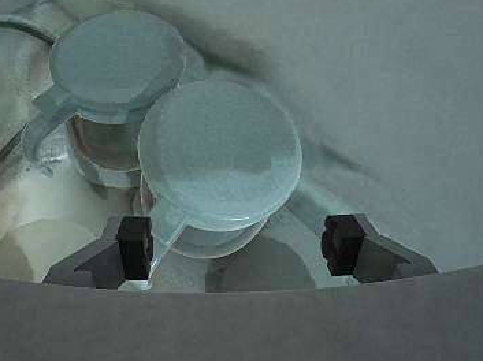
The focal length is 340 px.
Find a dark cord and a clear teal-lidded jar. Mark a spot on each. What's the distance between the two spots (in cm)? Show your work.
Dark cord: pixel (25, 28), depth ≈ 29.6 cm
Clear teal-lidded jar: pixel (203, 172), depth ≈ 16.2 cm
Gap in the image plane ≈ 23.2 cm
Depth gap = 29.6 - 16.2 = 13.4 cm
Straight-line distance = √(gap in the image plane² + depth gap²) = √(23.2² + 13.4²) = 26.8 cm
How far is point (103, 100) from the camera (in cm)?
17.5
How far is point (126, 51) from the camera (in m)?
0.193
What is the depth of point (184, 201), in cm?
15.4
